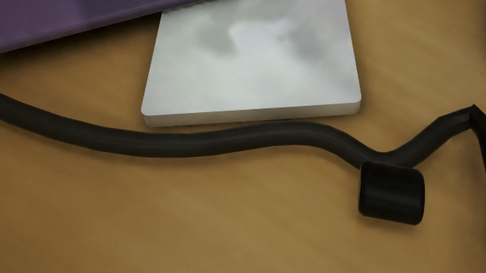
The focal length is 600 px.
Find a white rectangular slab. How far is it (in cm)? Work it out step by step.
Pixel: (226, 50)
Opposite edges: (148, 73), (351, 38)
Span in pixels = √((351 − 148)² + (73 − 38)²) = 206 px
Physical span ≈ 5.7 cm
Depth = focal length × physical span ÷ span in pixels = 600 × 5.7 ÷ 206 = 16.6 cm
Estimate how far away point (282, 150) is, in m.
0.162
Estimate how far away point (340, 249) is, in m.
0.149
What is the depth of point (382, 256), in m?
0.149
